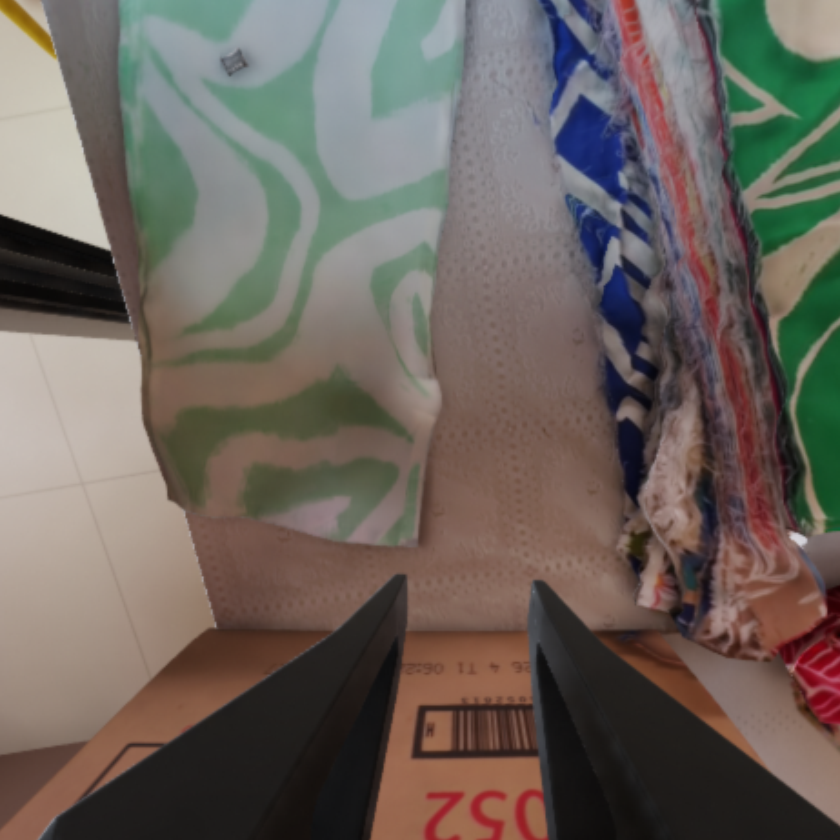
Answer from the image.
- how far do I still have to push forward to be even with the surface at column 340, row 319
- 24.6 centimeters
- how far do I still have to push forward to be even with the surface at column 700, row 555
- 16.7 centimeters
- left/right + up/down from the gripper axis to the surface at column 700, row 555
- 15.8 centimeters right / 11.1 centimeters down
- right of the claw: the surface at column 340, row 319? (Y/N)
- N
